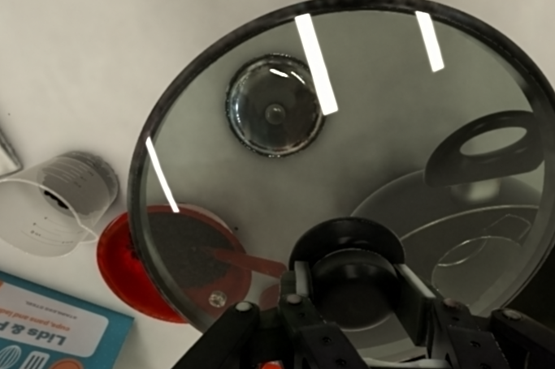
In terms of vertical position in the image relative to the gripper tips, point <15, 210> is further up.
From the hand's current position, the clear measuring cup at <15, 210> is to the left.
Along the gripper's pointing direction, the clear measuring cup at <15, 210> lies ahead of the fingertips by 13.6 cm.
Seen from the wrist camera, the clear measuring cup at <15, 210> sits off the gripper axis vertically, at 0.2 cm up.
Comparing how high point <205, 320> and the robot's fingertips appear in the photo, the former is lower.
